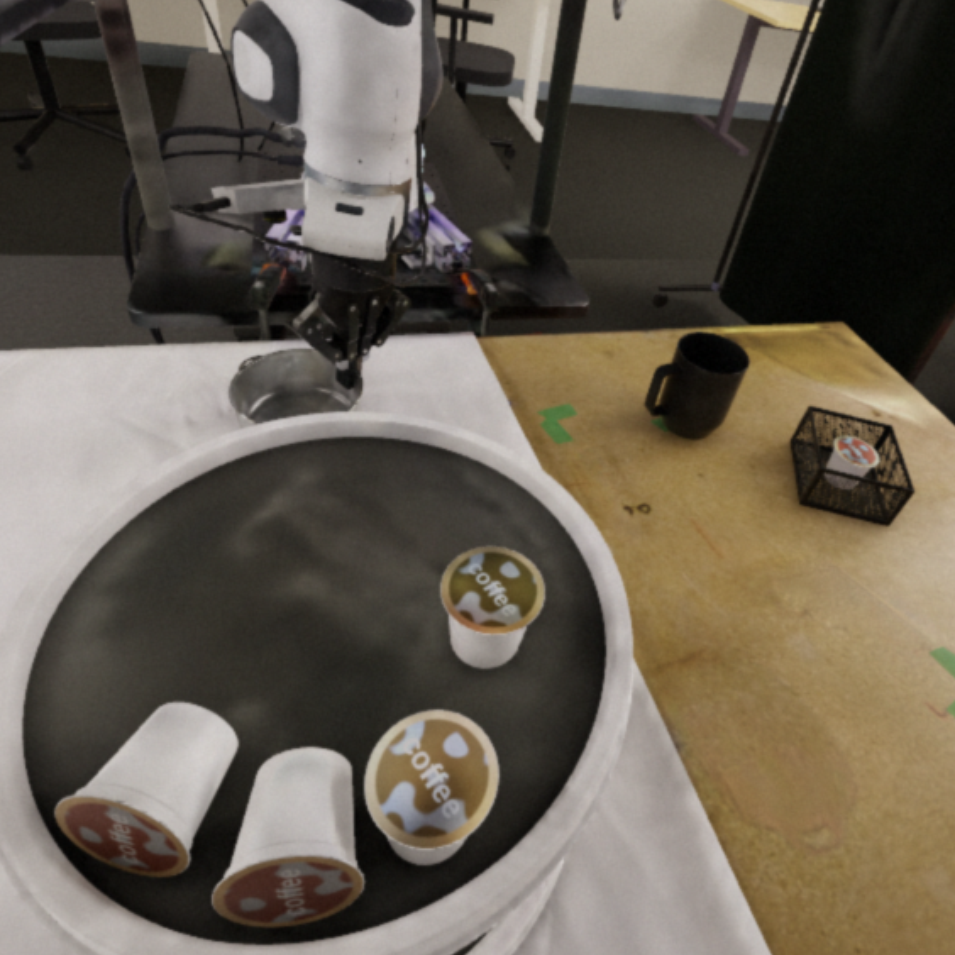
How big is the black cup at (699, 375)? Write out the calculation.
Physical span ≈ 12.4 cm
Opposite edges: (671, 431), (720, 335)
Span in pixels = √((720 − 671)² + (431 − 335)²) = 108 px
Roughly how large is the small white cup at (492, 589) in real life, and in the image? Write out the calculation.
Physical span ≈ 5.9 cm
Opposite edges: (455, 653), (515, 552)
Span in pixels = √((515 − 455)² + (653 − 552)²) = 117 px
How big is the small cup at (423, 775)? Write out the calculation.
Physical span ≈ 5.0 cm
Opposite edges: (382, 735), (475, 827)
Span in pixels = √((475 − 382)² + (827 − 735)²) = 131 px
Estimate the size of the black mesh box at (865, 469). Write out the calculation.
Physical span ≈ 13.1 cm
Opposite edges: (790, 451), (910, 481)
Span in pixels = √((910 − 790)² + (481 − 451)²) = 124 px
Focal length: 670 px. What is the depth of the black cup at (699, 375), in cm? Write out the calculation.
Distance from the camera = focal length × physical span ÷ span in pixels = 670 × 12.4 ÷ 108 = 76.9 cm
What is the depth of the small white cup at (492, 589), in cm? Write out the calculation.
Distance from the camera = focal length × physical span ÷ span in pixels = 670 × 5.9 ÷ 117 = 33.8 cm
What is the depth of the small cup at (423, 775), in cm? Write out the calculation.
Distance from the camera = focal length × physical span ÷ span in pixels = 670 × 5.0 ÷ 131 = 25.6 cm
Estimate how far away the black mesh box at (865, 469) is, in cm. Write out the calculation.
Distance from the camera = focal length × physical span ÷ span in pixels = 670 × 13.1 ÷ 124 = 70.8 cm
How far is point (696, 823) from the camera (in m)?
0.456
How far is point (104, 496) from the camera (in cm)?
58.8
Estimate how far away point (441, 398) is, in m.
0.765
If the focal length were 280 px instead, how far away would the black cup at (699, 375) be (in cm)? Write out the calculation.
Distance from the camera = focal length × physical span ÷ span in pixels = 280 × 12.4 ÷ 108 = 32.1 cm
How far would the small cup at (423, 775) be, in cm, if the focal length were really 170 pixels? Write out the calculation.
Distance from the camera = focal length × physical span ÷ span in pixels = 170 × 5.0 ÷ 131 = 6.5 cm
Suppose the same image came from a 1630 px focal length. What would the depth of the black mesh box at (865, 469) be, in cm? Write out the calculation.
Distance from the camera = focal length × physical span ÷ span in pixels = 1630 × 13.1 ÷ 124 = 172.2 cm
